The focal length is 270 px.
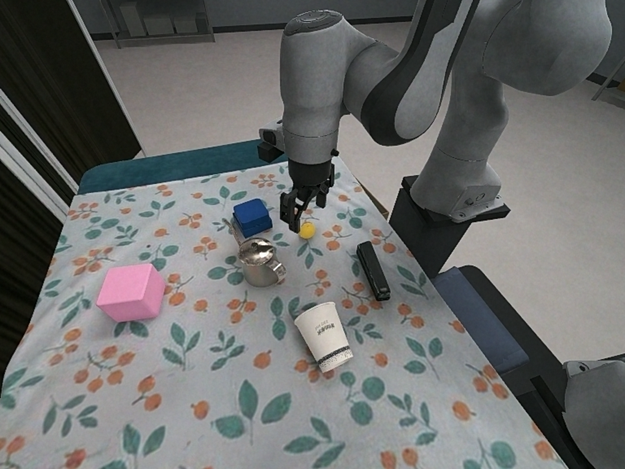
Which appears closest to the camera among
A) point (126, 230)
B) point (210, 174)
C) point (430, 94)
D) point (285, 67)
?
point (430, 94)

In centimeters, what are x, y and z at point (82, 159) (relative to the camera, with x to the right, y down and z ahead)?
(-107.9, -35.0, 128.2)

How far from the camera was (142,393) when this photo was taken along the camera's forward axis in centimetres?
41.0

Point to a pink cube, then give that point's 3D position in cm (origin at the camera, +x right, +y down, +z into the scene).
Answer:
(137,301), at (-28.3, 10.9, 44.2)

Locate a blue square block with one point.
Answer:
(258,216)

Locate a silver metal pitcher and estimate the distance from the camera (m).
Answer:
(253, 276), 0.506 m

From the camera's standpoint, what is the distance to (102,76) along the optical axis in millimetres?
1354

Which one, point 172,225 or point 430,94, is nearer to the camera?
point 430,94

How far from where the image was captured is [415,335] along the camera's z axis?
1.564 ft

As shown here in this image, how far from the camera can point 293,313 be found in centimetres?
49.8

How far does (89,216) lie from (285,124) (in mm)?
563

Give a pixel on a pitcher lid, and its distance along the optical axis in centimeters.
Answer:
(256,247), 48.8 centimeters

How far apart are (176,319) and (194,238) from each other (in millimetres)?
191

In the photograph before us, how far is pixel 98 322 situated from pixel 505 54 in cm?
79.4

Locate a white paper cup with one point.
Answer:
[316,321]

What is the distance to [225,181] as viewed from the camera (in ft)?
2.445

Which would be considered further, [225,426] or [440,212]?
[440,212]

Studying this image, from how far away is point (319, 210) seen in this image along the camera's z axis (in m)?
0.677

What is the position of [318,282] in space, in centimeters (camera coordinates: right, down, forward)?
(1.2, 9.5, 54.3)

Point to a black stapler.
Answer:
[367, 252]

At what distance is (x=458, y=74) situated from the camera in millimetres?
495

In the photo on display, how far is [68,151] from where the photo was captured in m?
1.211

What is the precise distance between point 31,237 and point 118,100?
1.014 metres
